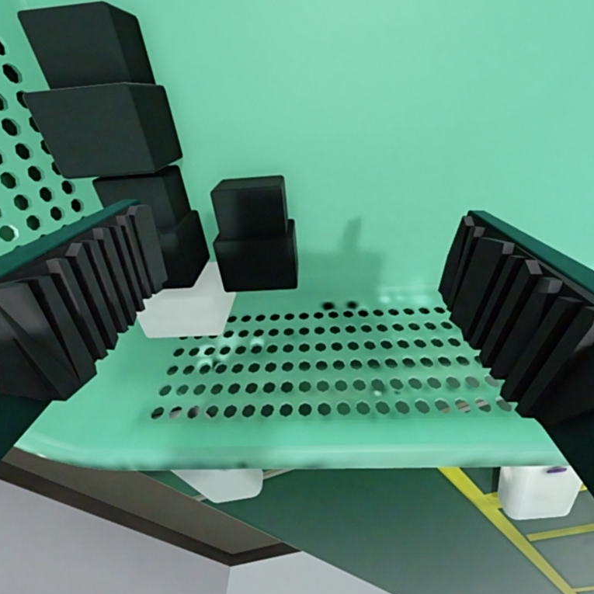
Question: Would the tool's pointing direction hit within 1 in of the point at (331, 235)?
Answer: no

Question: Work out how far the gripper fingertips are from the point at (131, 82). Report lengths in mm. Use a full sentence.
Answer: From the end effector fingertips to the point at (131, 82) it is 115 mm.

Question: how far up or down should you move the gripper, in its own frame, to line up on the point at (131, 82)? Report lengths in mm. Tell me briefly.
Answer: Move the gripper 43 mm up.

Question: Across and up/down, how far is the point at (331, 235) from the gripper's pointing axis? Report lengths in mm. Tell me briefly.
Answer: The gripper should go 18 mm right and 39 mm down.

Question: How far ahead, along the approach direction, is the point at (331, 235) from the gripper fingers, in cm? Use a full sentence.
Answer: For the fingertips to be even with the point at (331, 235), the arm must advance 10 cm.

